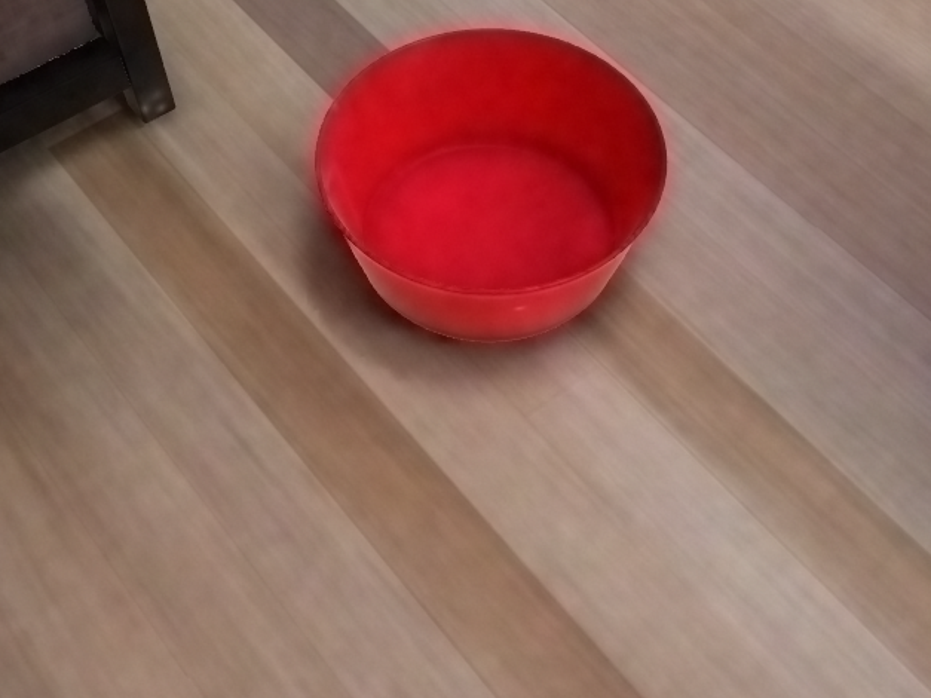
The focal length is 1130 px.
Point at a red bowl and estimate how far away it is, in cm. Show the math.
Location: (477, 125)
Opposite edges: (390, 307), (571, 44)
Size in the image = sqrt((571 - 390)^2 + (307 - 44)^2) = 319 px
Real size ≈ 11.7 cm
Depth = focal length * real size / size in the image = 1130 * 11.7 / 319 = 41.4 cm
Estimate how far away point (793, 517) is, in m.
0.365
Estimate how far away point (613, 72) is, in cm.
39.7
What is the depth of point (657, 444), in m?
0.378
